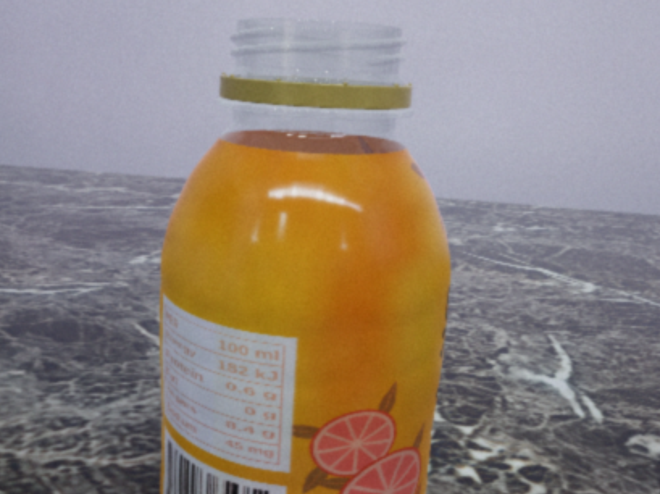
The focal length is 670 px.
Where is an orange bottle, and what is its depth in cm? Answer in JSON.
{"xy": [260, 391], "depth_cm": 12.4}
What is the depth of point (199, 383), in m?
0.13
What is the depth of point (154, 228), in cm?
42.4
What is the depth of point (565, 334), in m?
0.29
